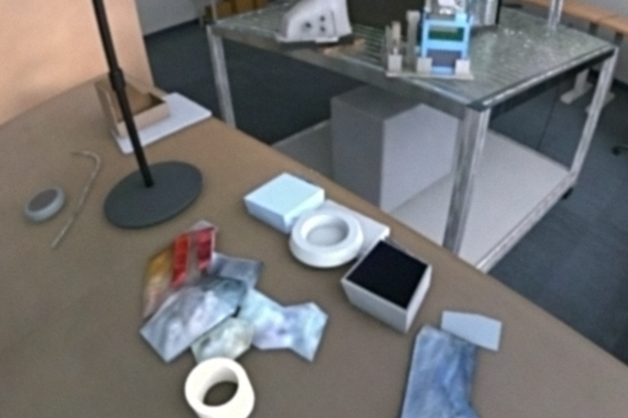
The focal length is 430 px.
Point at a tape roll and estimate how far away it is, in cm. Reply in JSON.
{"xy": [201, 385], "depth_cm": 46.8}
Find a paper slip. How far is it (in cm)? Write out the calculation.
Pixel: (486, 332)
Endpoints: (442, 318), (499, 337)
Apparent size = sqrt((499 - 442)**2 + (337 - 318)**2) = 60 px
True size ~ 8.0 cm
Distance from the camera = focal length * true size / apparent size = 430 * 8.0 / 60 = 57.3 cm
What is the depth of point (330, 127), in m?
2.15
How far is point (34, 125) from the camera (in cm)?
106.5
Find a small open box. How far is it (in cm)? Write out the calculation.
Pixel: (390, 281)
Endpoints: (357, 263), (421, 300)
Apparent size = sqrt((421 - 357)**2 + (300 - 263)**2) = 74 px
True size ~ 9.9 cm
Distance from the camera = focal length * true size / apparent size = 430 * 9.9 / 74 = 57.5 cm
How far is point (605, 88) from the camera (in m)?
1.52
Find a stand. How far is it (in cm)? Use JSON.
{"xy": [178, 184], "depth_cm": 74.4}
